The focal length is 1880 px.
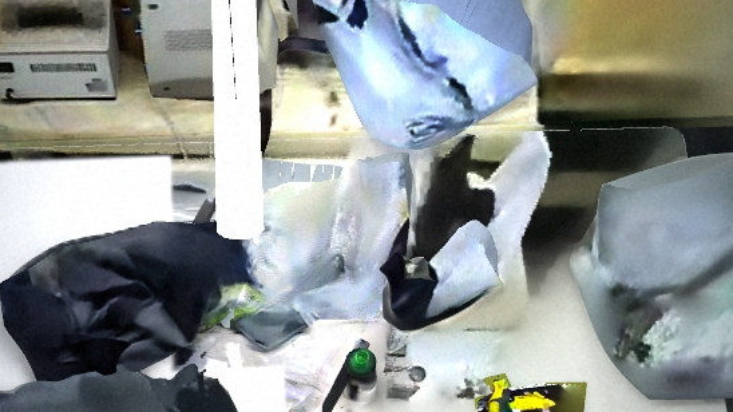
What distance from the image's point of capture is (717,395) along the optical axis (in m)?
3.225

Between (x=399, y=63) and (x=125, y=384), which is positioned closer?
(x=125, y=384)

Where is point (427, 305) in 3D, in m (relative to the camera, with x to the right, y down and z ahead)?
(0.104, 0.171, 3.231)

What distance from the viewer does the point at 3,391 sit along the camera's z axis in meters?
3.184

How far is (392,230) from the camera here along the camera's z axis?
3287 millimetres

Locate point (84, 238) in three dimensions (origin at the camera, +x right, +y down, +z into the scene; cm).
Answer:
(-49.2, 5.7, 329.0)

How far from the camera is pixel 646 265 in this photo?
10.492 ft

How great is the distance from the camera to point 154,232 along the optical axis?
3301mm

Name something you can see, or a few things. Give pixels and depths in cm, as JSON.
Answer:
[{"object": "white bag", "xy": [472, 262], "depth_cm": 325.9}]

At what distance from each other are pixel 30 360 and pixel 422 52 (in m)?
0.875

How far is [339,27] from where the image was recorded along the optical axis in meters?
3.475

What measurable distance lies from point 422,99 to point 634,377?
0.621m

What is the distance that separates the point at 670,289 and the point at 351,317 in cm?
55.5

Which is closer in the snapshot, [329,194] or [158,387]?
[158,387]

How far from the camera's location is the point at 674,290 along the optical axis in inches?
125.92

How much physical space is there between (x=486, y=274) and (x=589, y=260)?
184mm

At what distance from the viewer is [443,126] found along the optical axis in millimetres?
3401
